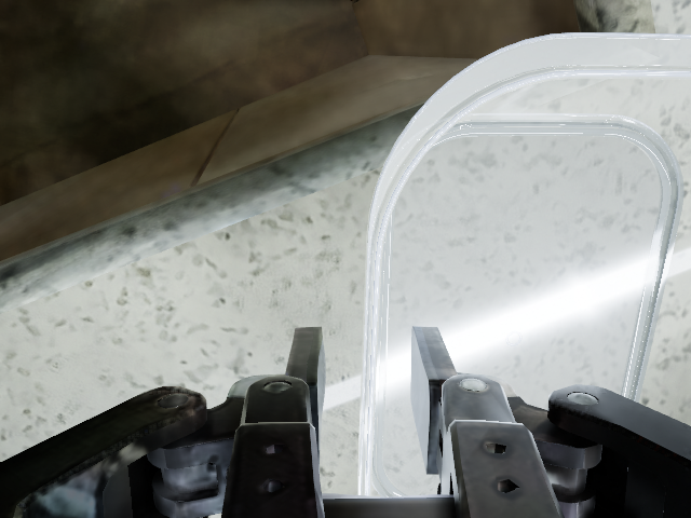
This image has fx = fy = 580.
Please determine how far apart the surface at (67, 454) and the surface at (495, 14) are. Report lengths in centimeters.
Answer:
36.0 cm
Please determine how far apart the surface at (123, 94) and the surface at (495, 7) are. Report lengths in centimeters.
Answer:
77.6 cm
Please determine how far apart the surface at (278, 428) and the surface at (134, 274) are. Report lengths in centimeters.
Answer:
11.9 cm
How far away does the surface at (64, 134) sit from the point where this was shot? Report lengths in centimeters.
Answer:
98.0 cm
